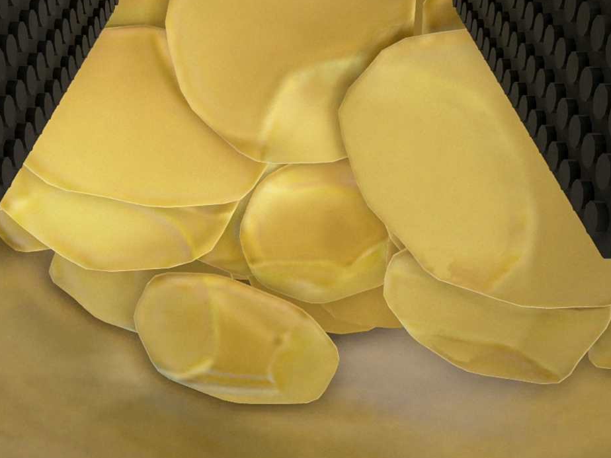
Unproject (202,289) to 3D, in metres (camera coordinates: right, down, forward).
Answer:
(-0.025, 0.015, 0.186)

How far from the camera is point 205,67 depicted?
14.1 centimetres

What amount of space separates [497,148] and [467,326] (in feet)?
0.16

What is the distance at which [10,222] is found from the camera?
7.77 inches

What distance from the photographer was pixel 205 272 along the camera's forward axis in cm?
19.4

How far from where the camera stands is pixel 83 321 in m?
0.21

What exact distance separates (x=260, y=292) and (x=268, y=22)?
0.07m

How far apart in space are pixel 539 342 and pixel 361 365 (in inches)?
2.58

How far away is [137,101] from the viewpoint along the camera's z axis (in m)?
0.15

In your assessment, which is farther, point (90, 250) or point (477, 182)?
point (90, 250)

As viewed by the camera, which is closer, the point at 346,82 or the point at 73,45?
the point at 73,45

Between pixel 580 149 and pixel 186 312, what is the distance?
5.21 inches

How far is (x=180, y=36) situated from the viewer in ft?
0.45

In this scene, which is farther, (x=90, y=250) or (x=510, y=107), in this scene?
(x=90, y=250)

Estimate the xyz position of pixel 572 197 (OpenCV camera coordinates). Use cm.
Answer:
(2.6, -0.3, 7.4)

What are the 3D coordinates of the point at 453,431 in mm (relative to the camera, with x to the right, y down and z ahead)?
(39, 54, 203)

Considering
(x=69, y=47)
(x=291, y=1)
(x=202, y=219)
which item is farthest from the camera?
(x=202, y=219)

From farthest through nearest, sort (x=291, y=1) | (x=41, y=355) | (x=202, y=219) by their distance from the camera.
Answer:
1. (x=41, y=355)
2. (x=202, y=219)
3. (x=291, y=1)

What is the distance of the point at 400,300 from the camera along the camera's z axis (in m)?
0.17

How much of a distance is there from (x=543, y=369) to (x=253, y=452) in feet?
0.25

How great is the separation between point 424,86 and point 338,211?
51 millimetres

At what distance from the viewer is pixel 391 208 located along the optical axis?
15.4cm

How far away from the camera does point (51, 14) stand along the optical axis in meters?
0.09
